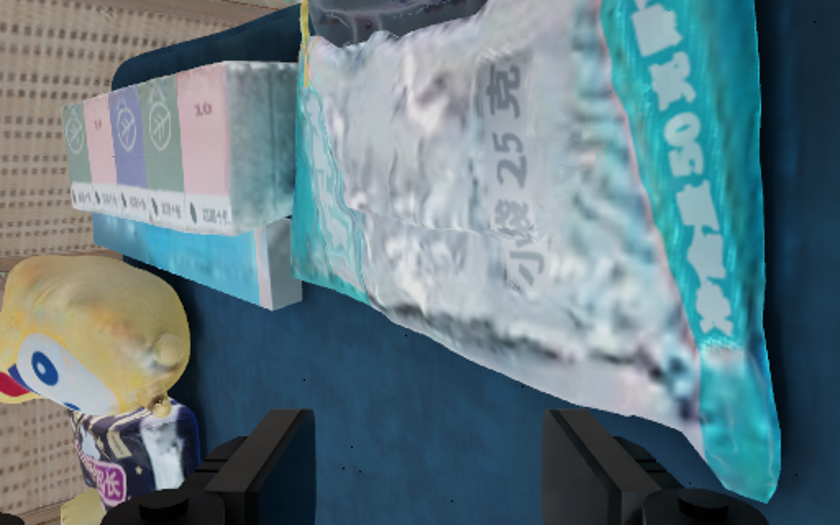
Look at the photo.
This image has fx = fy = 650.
Prompt: Which way should you move, and how far in each direction, so you point directly at point (x=661, y=92), in inches?
Response: Right: 2.3 inches, up: 2.9 inches

Prompt: In the wrist camera image, what side-to-side and up-down translation aligns the tool tip with the multicolored tissue pack at (x=145, y=161), in inches?
Response: Left: 6.2 inches, up: 3.0 inches

Prompt: Tell me which way, left or right, the TCP should go for the yellow plush toy at (x=114, y=361).
Response: Left

Prompt: Let me know if point (x=709, y=23) or point (x=388, y=373) is nearer to the fingertips.
Response: Point (x=709, y=23)

Prompt: How much distance separates the camera from the multicolored tissue pack at (x=145, y=161), in inches?
Response: 14.6 inches

